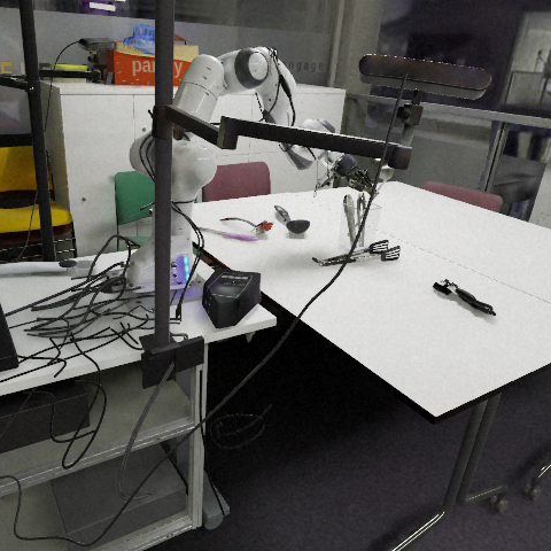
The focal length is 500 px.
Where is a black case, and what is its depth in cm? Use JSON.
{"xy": [238, 295], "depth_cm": 124.4}
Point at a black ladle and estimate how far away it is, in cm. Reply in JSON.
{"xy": [290, 224], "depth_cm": 191.4}
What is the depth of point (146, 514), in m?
1.470
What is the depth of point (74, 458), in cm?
122.2
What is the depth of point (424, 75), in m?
0.679
